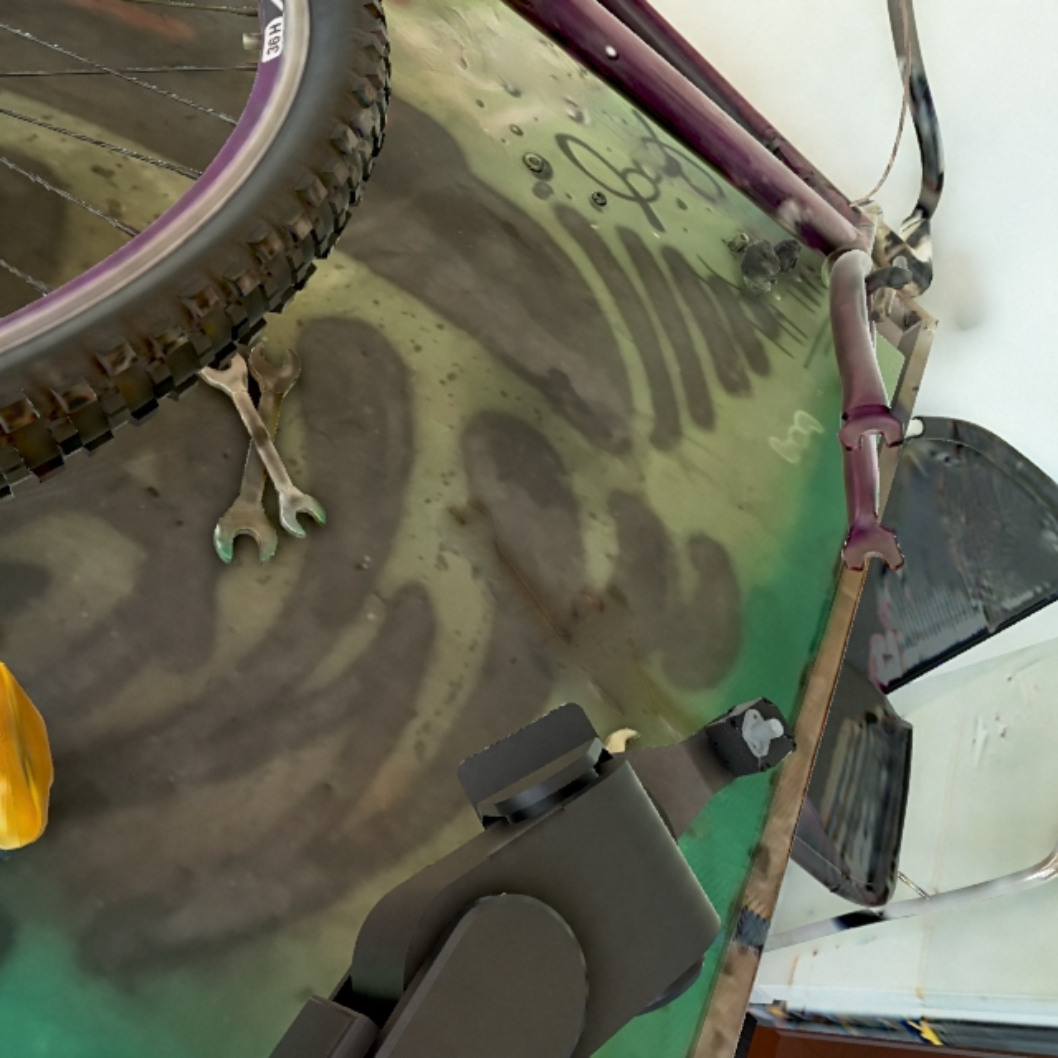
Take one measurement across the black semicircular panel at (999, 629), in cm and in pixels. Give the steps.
True size: about 63.7 cm
Edge pixels: (923, 914), (1043, 471)
Apparent size = sqrt((1043 - 923)^2 + (914 - 471)^2) = 459 px
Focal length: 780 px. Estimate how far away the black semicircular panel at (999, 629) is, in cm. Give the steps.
Distance from the camera = focal length * true size / apparent size = 780 * 63.7 / 459 = 108.2 cm
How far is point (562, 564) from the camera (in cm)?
54.1
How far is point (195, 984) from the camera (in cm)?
34.7
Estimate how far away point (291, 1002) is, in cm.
35.8
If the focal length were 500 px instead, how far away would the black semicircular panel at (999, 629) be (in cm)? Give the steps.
Distance from the camera = focal length * true size / apparent size = 500 * 63.7 / 459 = 69.4 cm
